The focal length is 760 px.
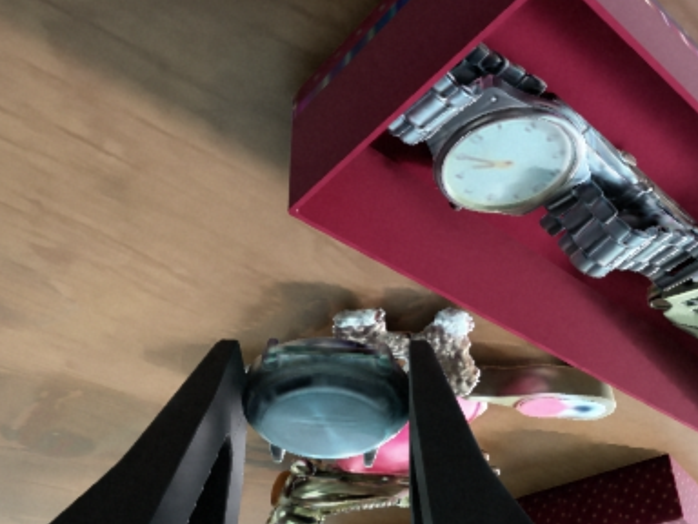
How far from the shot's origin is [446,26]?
4.89 inches

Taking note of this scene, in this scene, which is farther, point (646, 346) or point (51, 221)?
point (646, 346)

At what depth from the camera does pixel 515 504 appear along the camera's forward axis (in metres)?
0.081

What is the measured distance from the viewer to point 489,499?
0.270ft

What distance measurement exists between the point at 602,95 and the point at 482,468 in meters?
0.105

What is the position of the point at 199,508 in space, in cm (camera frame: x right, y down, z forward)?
(-2.2, 3.7, 11.3)

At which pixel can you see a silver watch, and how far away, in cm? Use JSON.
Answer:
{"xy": [553, 146], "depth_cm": 16.2}

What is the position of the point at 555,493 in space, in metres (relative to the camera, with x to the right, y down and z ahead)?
(0.091, 0.102, 0.327)

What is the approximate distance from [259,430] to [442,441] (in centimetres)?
4.2

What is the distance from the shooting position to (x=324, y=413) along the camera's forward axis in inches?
4.69

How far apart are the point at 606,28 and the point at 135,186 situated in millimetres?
111

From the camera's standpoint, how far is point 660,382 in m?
0.214

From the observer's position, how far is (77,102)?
168 mm

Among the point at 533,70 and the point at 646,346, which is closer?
the point at 533,70

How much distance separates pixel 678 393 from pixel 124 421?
18.7cm

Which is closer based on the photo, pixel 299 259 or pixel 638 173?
pixel 638 173

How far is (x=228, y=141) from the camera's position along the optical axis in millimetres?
176

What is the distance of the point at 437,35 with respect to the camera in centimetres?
12.5
